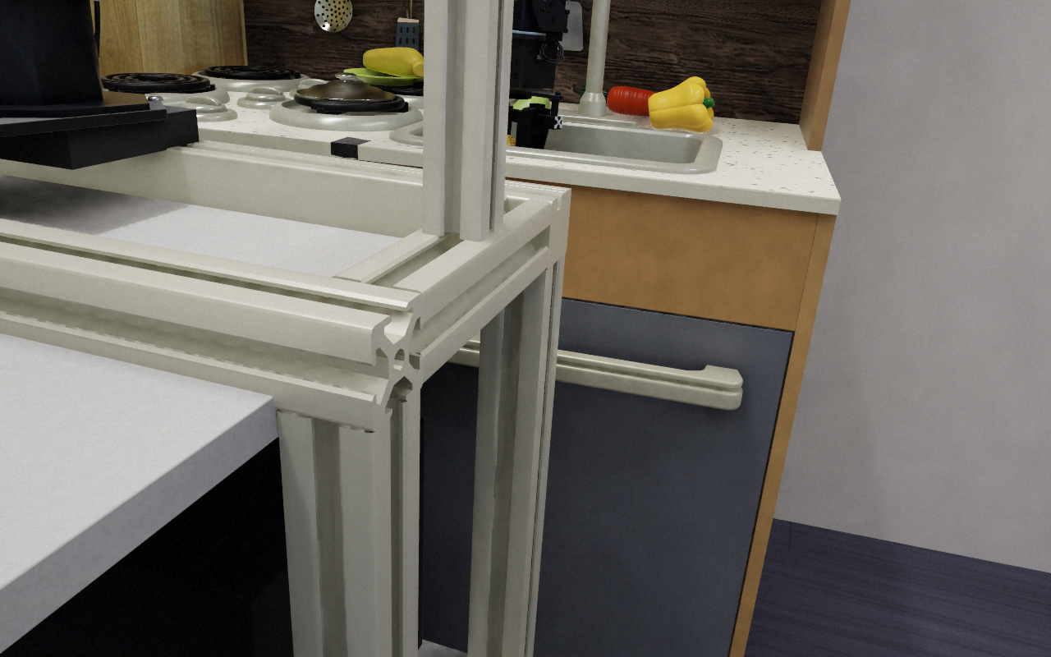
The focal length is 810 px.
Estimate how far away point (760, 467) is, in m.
0.64
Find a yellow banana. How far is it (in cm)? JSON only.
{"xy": [399, 62], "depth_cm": 88.8}
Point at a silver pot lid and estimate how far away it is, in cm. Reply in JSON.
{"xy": [354, 88], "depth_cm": 72.4}
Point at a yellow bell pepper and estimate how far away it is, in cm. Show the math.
Position in the image: (666, 107)
Opposite edges: (647, 101), (714, 105)
Span in the image = √((714 − 647)² + (105 − 101)²) = 67 px
Physical span ≈ 6.4 cm
Distance = focal length × physical span / span in the image = 810 × 6.4 / 67 = 77.4 cm
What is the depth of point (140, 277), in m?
0.30
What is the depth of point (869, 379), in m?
1.05
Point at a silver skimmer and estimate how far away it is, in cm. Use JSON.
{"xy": [319, 19], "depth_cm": 98.0}
